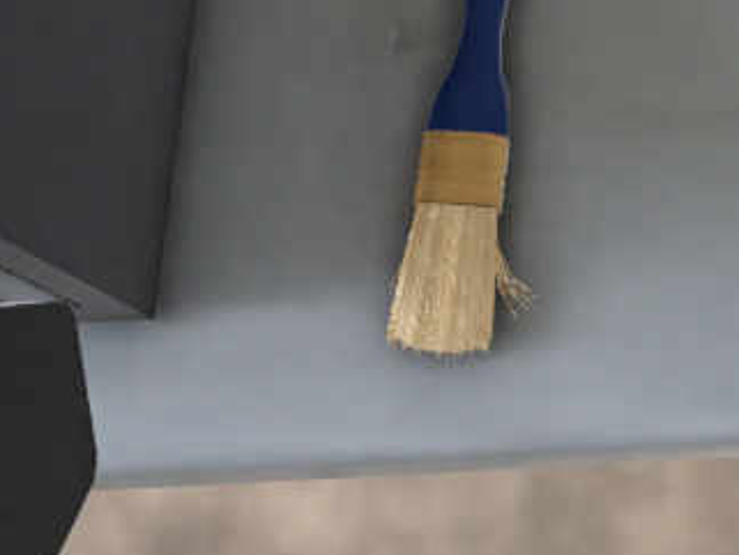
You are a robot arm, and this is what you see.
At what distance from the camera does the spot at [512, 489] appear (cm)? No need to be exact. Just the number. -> 102
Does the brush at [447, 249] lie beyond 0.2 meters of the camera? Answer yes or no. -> yes
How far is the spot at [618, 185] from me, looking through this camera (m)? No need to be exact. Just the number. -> 0.33
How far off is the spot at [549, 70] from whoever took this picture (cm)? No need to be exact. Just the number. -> 35
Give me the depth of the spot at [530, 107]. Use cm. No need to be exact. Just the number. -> 35
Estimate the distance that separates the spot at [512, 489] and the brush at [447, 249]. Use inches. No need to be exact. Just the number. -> 29
